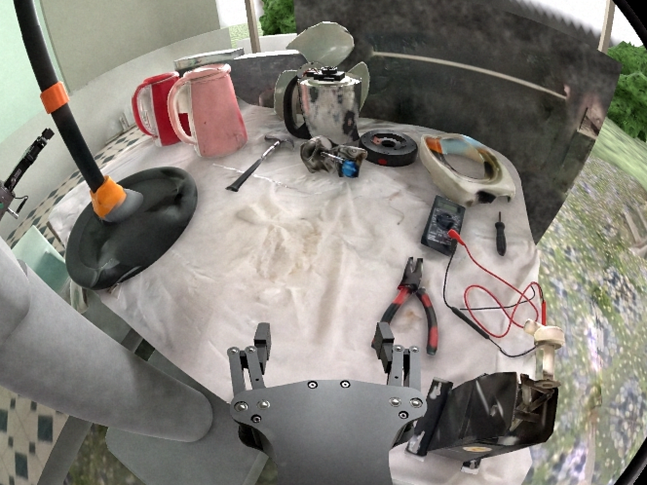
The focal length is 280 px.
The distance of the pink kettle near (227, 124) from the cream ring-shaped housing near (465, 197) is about 61.6 cm.
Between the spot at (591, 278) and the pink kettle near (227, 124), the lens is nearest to the pink kettle near (227, 124).
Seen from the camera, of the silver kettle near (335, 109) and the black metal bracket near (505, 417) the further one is the silver kettle.
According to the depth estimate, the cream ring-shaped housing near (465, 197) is 53.3 cm from the camera.
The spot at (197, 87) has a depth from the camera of 57.8 cm.
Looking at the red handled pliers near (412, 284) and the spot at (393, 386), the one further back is the red handled pliers near (412, 284).
